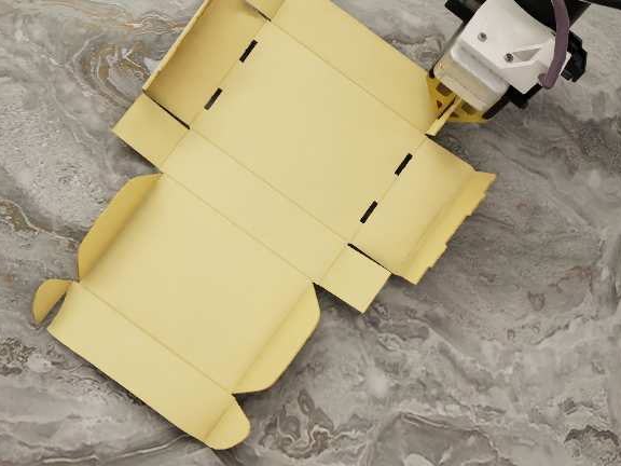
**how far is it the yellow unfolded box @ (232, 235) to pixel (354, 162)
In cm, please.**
10.7 cm.

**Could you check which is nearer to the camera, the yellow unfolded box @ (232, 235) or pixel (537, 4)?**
Pixel (537, 4).

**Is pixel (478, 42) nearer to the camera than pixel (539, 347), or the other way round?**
Pixel (478, 42).

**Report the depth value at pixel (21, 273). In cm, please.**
58.3 cm.

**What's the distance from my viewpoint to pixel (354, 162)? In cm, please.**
60.4 cm.

